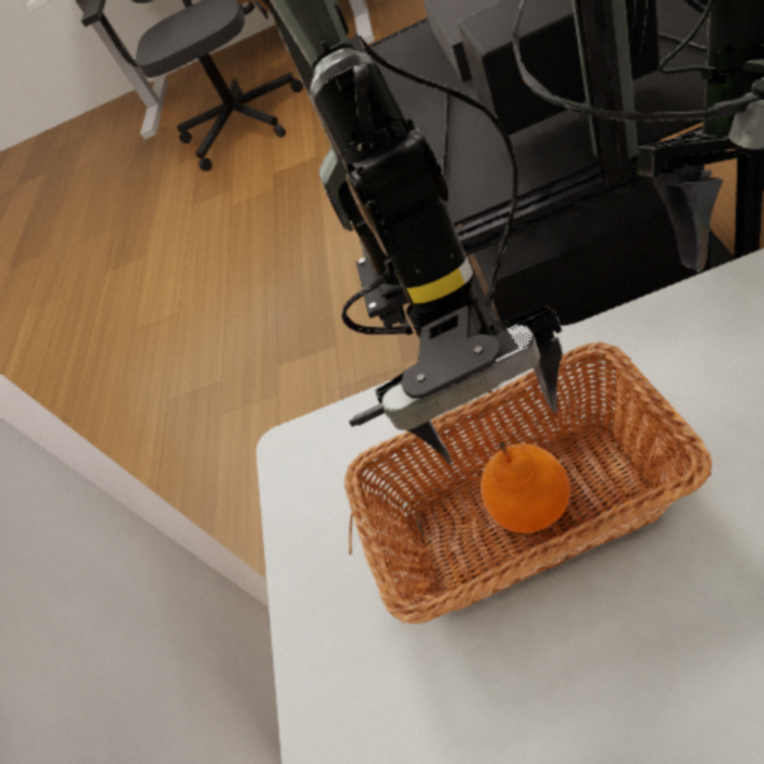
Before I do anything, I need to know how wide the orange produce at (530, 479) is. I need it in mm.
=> 82mm
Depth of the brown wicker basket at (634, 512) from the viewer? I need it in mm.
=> 543mm
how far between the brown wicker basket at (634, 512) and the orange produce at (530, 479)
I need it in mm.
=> 99mm
